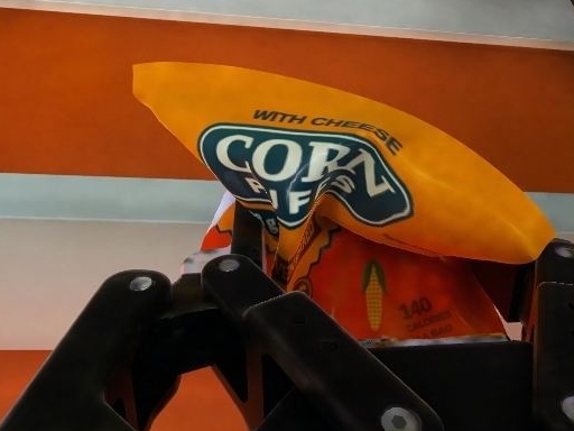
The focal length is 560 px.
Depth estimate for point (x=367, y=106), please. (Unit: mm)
136

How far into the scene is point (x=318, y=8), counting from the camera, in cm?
67.0

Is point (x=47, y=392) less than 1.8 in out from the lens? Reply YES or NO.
NO

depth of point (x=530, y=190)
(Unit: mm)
565

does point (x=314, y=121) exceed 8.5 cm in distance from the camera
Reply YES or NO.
YES

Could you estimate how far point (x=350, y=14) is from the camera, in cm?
67.1

